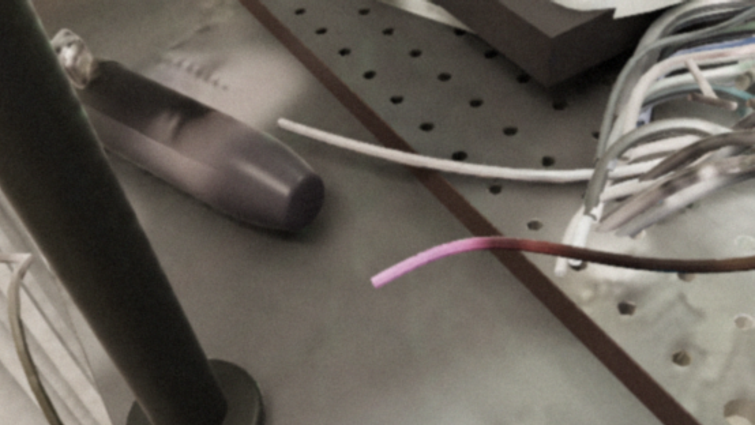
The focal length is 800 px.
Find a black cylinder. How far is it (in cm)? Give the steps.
Location: (153, 112)
Edge pixels: (159, 177), (198, 100)
Size in pixels = √((198 - 159)² + (177 - 100)²) = 86 px
Real size ≈ 3.8 cm
Distance = focal length × real size / size in pixels = 800 × 3.8 / 86 = 35.3 cm
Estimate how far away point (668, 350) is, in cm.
25.7
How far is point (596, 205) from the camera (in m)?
0.296
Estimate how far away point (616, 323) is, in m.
0.267
